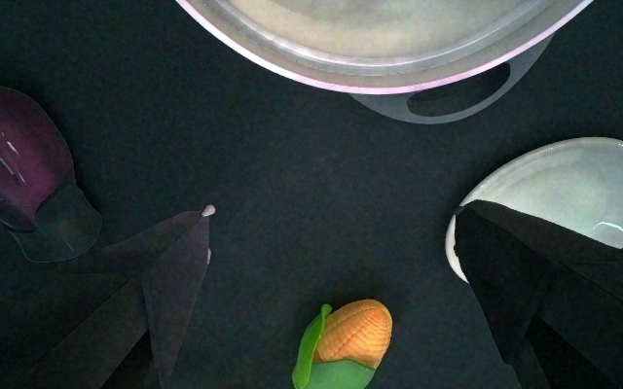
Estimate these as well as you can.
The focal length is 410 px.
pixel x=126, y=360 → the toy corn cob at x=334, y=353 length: 16.7 centimetres
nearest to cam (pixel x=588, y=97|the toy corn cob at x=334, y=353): pixel x=588, y=97
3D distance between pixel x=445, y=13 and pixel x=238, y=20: 6.1 centimetres
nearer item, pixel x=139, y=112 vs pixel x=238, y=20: pixel x=238, y=20
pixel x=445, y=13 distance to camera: 11.8 centimetres
